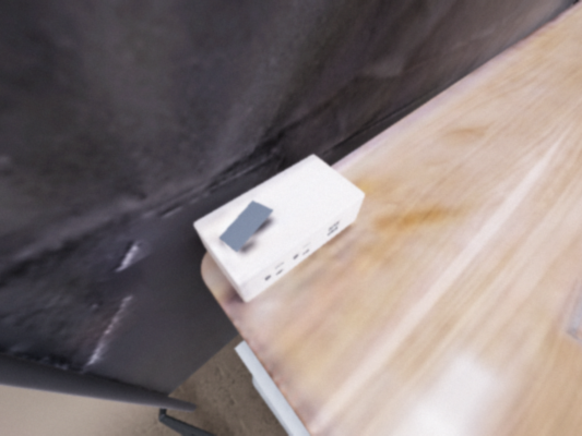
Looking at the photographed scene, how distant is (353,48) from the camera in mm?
255

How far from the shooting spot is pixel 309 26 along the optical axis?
8.13 inches

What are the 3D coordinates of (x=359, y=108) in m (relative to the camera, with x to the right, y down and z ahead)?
(0.089, -0.143, 0.335)

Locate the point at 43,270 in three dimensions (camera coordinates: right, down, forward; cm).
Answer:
(-19.4, 4.1, 19.8)

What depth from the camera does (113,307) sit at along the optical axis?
0.28m

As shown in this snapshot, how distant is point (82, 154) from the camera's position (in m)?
0.16

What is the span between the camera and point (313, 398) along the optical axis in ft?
0.61

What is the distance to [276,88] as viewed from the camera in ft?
0.74

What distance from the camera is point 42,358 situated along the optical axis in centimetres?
25.7

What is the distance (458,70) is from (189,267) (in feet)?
1.80

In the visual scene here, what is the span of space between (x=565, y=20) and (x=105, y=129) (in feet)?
3.30

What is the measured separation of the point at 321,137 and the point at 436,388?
27.3 centimetres

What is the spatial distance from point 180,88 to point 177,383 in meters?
0.64

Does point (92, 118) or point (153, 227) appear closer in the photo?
point (92, 118)

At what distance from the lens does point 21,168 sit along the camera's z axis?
0.485 ft

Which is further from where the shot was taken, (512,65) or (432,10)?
(512,65)

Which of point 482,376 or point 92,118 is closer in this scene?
point 92,118
